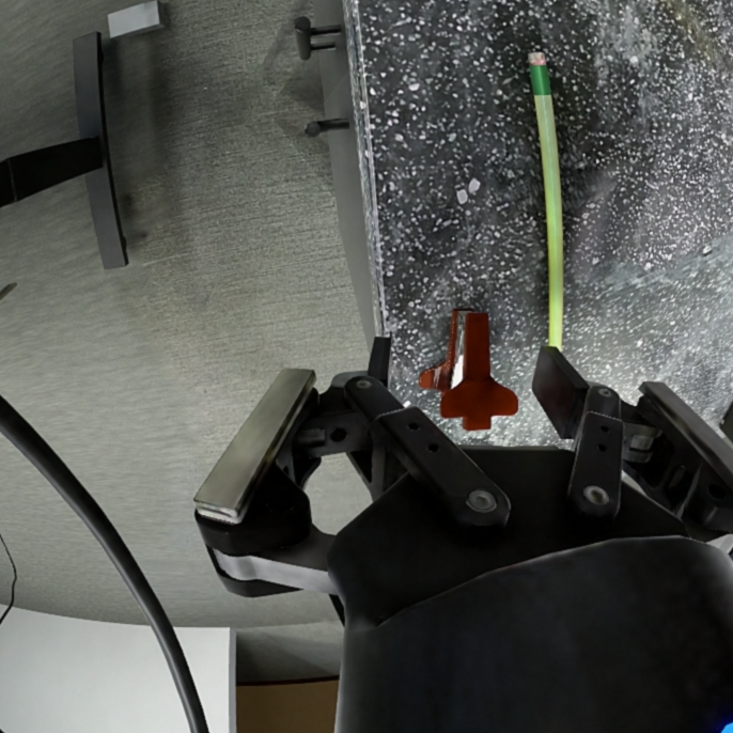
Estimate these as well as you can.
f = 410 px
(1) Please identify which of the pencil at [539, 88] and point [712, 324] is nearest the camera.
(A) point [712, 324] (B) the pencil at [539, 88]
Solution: B
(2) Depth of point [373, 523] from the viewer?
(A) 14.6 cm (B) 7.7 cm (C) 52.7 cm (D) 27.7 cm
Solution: B
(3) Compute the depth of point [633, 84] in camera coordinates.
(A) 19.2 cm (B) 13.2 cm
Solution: B
